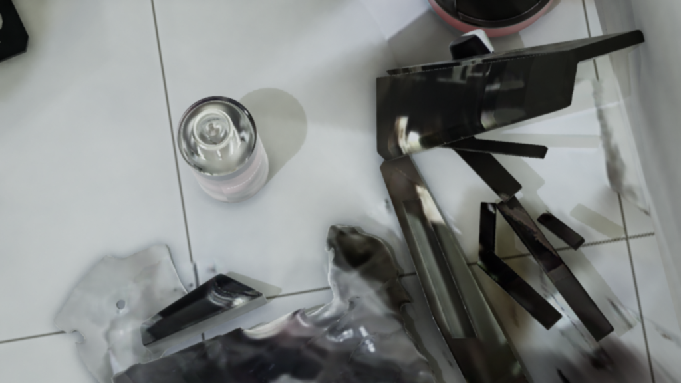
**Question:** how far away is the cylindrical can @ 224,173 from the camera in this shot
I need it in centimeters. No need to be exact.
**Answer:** approximately 218 cm

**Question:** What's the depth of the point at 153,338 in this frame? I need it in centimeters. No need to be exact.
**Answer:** approximately 223 cm

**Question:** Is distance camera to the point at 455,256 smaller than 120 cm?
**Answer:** no

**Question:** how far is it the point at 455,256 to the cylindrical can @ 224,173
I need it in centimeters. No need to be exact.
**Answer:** approximately 25 cm

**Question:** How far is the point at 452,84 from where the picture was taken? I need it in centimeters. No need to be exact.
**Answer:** approximately 220 cm

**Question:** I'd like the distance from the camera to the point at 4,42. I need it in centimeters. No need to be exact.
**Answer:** approximately 237 cm

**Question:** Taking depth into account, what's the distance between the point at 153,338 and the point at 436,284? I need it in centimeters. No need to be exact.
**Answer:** approximately 27 cm

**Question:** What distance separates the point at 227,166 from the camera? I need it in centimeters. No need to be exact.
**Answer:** approximately 218 cm

